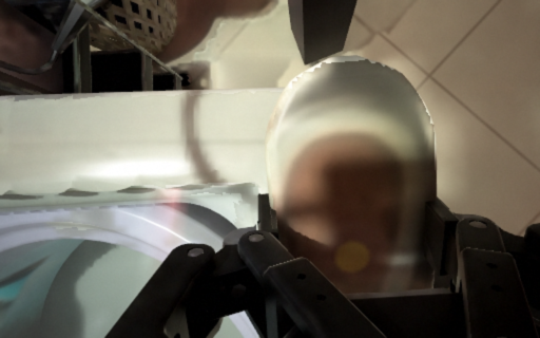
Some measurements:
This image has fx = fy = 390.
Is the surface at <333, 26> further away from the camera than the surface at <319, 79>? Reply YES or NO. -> YES
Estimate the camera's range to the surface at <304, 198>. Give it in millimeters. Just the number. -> 145
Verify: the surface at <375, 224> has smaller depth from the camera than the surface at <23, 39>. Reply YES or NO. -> YES
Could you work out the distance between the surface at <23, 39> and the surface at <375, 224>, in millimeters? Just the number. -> 561
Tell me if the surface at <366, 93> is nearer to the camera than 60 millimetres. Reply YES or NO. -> NO
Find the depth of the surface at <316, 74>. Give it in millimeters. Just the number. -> 139
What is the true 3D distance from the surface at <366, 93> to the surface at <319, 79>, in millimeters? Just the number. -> 18
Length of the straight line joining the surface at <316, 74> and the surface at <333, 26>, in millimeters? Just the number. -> 799
